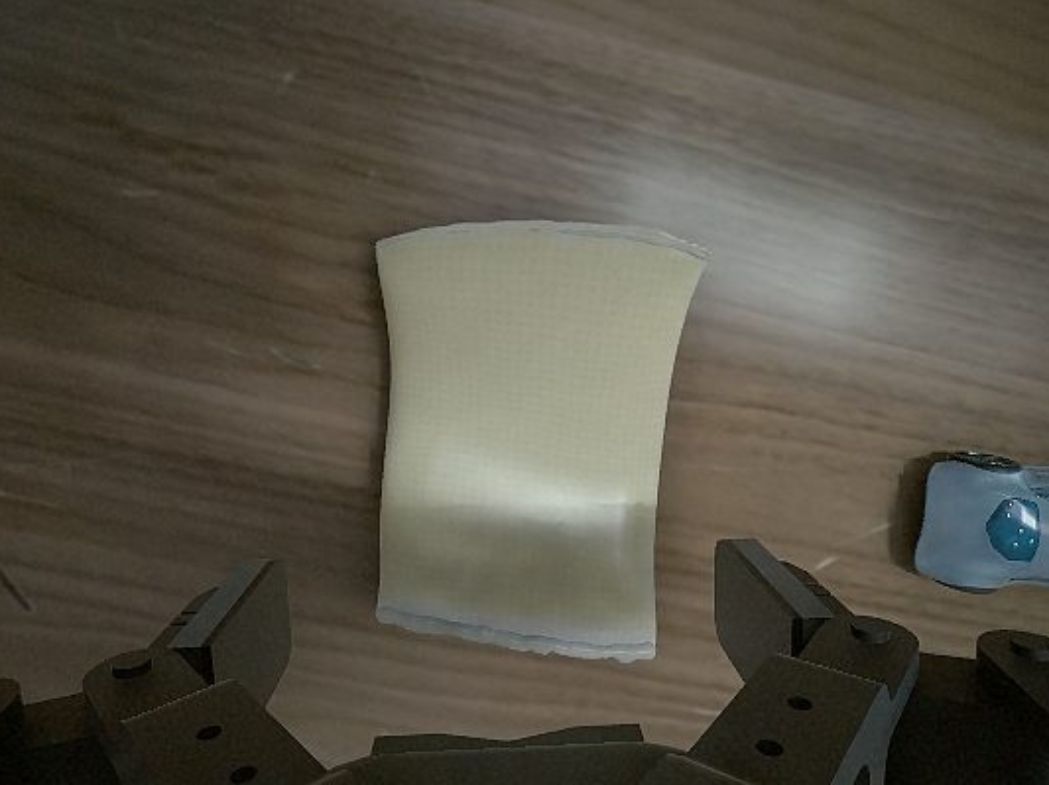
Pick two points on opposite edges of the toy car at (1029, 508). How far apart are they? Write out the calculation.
Actual size ≈ 3.0 cm
Edge pixels: (1026, 584), (1031, 464)
Size in the image = sqrt((1031 - 1026)^2 + (584 - 464)^2) = 120 px
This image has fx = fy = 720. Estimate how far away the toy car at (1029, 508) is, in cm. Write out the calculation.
Depth = focal length * actual size / size in the image = 720 * 3.0 / 120 = 18.0 cm
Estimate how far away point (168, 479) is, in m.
0.189
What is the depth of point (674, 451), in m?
0.191
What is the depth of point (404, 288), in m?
0.168
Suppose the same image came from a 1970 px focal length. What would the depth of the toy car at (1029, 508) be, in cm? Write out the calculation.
Depth = focal length * actual size / size in the image = 1970 * 3.0 / 120 = 49.2 cm
